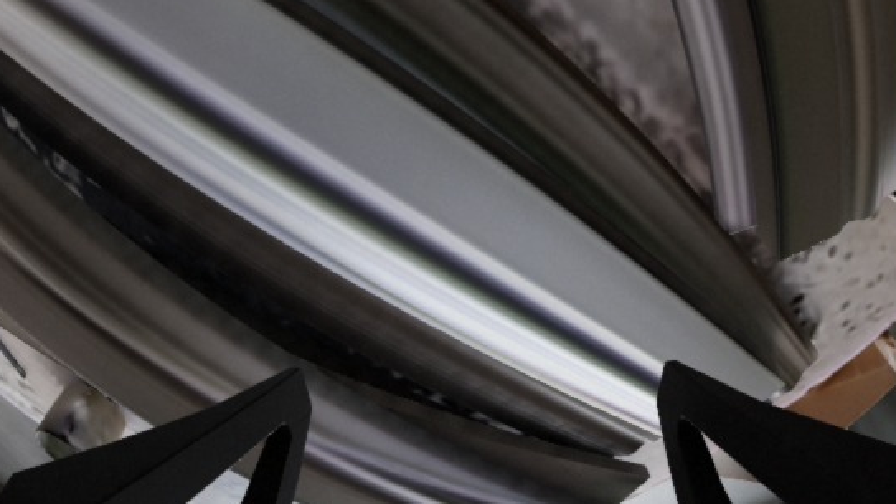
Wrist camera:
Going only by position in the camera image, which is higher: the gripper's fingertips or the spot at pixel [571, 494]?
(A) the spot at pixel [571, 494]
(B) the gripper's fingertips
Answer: B
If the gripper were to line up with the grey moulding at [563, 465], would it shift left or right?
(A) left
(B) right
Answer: B
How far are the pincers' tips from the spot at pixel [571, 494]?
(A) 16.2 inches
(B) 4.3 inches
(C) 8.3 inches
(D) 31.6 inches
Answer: C
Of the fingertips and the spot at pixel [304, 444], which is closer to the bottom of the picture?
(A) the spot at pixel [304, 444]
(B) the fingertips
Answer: A
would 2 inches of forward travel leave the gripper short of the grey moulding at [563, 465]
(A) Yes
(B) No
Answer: A
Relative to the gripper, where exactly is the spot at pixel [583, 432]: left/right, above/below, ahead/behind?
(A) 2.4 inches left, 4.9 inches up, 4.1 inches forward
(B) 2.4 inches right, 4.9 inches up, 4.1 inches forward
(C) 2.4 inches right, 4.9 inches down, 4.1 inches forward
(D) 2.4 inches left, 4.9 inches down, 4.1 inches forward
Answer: C
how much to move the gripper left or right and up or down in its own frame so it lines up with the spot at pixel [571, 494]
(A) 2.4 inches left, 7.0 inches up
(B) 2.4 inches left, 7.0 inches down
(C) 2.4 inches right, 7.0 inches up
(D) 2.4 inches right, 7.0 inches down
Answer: D
